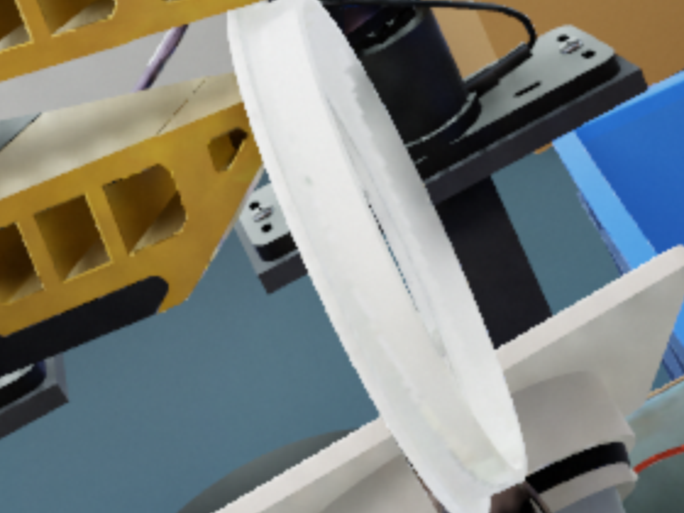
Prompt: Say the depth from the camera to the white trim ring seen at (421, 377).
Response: 192 millimetres

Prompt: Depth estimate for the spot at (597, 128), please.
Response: 1166 millimetres

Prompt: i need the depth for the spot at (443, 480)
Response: 203 millimetres

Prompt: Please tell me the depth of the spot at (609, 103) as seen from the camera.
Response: 720 millimetres

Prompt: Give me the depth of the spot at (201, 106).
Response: 219 millimetres

